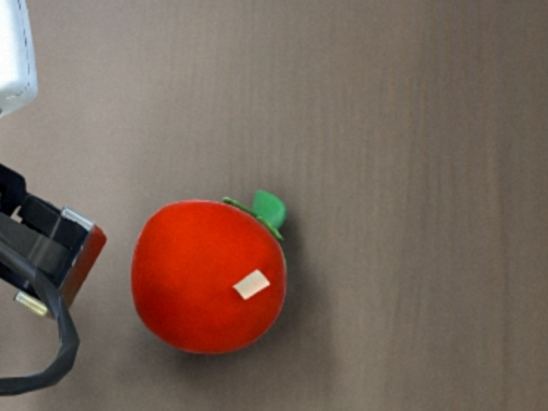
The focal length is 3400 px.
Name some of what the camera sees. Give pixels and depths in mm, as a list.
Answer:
- red tomato toy [184, 258]: 1098 mm

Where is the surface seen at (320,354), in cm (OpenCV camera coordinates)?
(1.5, 4.9, 112.9)

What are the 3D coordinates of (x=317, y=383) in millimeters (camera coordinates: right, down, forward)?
(14, 59, 1125)

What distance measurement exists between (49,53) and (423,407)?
19.6 centimetres

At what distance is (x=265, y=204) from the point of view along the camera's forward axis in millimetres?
1151

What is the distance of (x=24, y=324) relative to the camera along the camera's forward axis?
115.9 cm

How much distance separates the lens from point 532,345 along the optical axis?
111.4 cm

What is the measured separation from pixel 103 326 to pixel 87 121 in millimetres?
79

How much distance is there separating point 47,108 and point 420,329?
0.534 feet

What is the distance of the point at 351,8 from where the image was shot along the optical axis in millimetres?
1182

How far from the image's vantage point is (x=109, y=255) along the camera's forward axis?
3.814ft

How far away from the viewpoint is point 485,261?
113.0 cm

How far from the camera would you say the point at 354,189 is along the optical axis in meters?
1.15

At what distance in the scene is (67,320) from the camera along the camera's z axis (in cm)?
91.6

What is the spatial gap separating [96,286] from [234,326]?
0.07m
